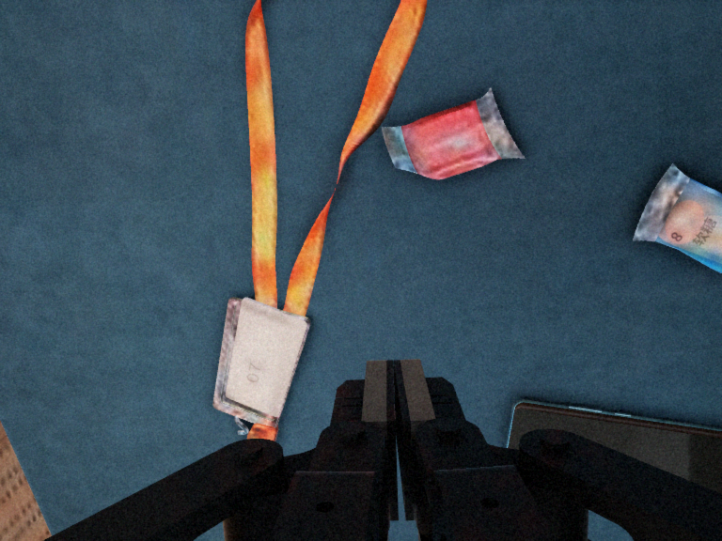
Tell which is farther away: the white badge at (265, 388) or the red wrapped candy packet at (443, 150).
I think the white badge.
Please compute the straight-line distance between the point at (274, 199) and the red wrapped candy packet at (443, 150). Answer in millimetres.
About 115 mm.
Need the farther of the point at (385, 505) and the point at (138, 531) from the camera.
Looks like the point at (385, 505).
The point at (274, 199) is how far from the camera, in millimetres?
Estimated at 399 mm.
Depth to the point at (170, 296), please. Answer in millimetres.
I'd say 446 mm.
